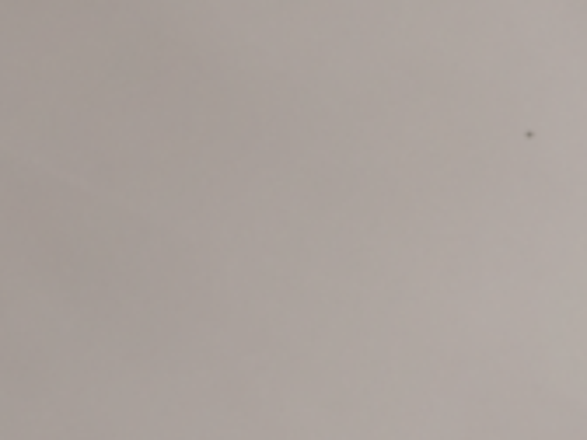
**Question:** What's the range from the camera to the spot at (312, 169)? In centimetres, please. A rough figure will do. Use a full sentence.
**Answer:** The spot at (312, 169) lies at roughly 30 centimetres from the camera.

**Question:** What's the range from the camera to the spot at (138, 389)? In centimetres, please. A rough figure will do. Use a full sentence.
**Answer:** The spot at (138, 389) lies at roughly 34 centimetres from the camera.

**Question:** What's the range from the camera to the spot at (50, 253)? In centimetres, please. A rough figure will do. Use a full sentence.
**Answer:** The spot at (50, 253) lies at roughly 32 centimetres from the camera.

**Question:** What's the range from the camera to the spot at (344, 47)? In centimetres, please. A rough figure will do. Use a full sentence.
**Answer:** The spot at (344, 47) lies at roughly 29 centimetres from the camera.

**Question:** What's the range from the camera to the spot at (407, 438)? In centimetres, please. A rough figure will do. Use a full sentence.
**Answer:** The spot at (407, 438) lies at roughly 35 centimetres from the camera.

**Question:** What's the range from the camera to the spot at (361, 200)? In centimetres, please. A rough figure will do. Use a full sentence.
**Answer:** The spot at (361, 200) lies at roughly 31 centimetres from the camera.

